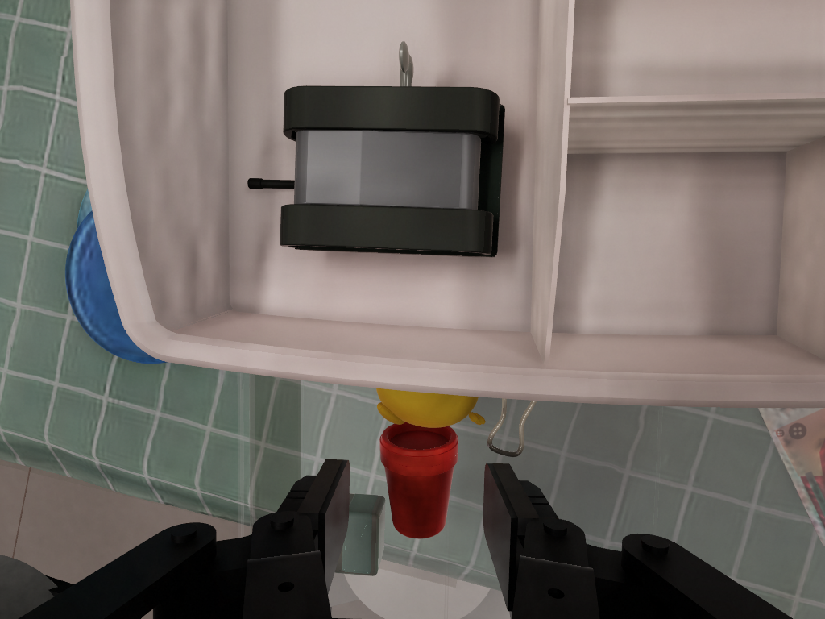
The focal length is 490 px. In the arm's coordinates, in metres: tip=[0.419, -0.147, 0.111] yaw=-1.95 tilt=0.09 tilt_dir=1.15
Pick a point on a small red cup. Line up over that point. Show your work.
Small red cup: at (407, 454)
Going straight down, the gripper lands at: (420, 480)
Offset right in the picture ≈ -0.004 m
Offset up in the picture ≈ 0.009 m
Picture right, in the arm's axes = (cos(yaw), sin(yaw)) = (cos(-1.95), sin(-1.95)) = (-0.370, -0.929)
Picture up, in the arm's axes = (-sin(yaw), cos(yaw)) = (0.929, -0.370)
Move = offset right · picture right + offset up · picture up = -0.004 · (-0.370, -0.929) + 0.009 · (0.929, -0.370) = (0.010, 0.000) m
Target = tip + move = (0.419, -0.147) + (0.010, 0.000) = (0.429, -0.147) m
Length of the move = √(0.010² + 0.000²) = 0.010 m
Lined up already (within 0.02 m)? 0.010 < 0.02, so yes
